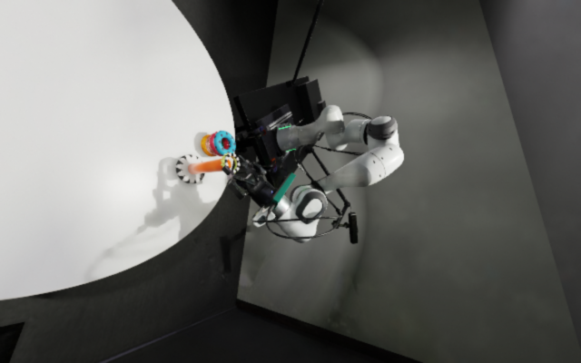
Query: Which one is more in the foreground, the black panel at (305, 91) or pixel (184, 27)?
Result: pixel (184, 27)
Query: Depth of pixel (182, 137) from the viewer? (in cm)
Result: approx. 64.0 cm
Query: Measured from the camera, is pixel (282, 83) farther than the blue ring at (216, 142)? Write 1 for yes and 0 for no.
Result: 1
